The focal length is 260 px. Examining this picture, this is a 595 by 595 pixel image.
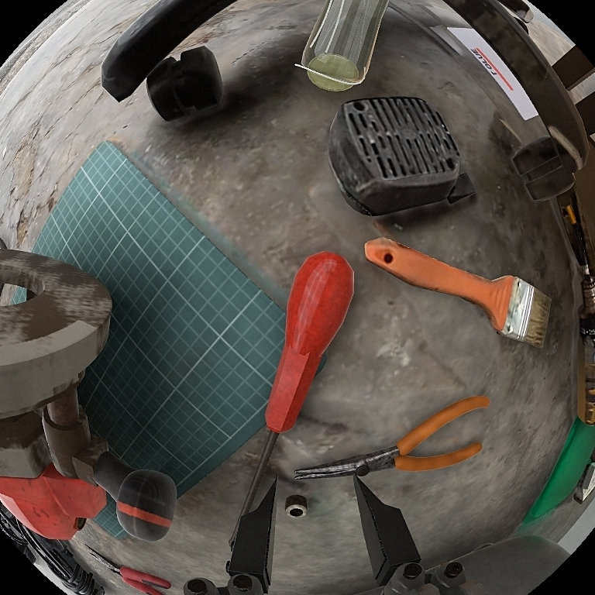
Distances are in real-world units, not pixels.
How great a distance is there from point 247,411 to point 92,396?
14.2cm

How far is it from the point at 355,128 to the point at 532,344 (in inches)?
9.08

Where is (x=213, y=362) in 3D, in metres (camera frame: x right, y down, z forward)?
(-0.056, 0.043, 0.163)

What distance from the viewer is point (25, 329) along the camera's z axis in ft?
0.221

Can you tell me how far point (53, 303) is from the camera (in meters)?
0.097

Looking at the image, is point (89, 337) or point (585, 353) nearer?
point (89, 337)

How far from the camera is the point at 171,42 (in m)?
0.096

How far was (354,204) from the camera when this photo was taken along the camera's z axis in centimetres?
16.1

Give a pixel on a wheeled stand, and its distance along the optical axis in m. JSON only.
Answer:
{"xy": [544, 153], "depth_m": 0.122}

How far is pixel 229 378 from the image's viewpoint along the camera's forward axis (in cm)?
16.3

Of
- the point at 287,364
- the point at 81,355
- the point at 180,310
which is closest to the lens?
the point at 81,355

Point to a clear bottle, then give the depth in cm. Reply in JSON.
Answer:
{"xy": [335, 38], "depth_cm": 11.2}

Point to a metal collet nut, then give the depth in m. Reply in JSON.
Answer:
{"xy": [294, 510], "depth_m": 0.162}

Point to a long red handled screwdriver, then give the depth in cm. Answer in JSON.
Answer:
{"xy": [320, 320], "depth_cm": 13.3}

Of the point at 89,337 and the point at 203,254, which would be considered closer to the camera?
the point at 89,337

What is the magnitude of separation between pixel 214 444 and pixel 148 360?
7.8cm

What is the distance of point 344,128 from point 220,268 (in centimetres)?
11.7

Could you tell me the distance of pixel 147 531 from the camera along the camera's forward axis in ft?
0.256

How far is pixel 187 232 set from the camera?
0.532ft

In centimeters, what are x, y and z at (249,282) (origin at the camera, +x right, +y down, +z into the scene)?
(-3.1, -1.0, 16.2)

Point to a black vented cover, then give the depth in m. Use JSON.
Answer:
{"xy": [370, 145], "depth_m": 0.131}

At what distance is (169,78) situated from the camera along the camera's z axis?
0.388ft

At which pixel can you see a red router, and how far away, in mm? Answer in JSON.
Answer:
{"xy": [66, 460], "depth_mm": 88}
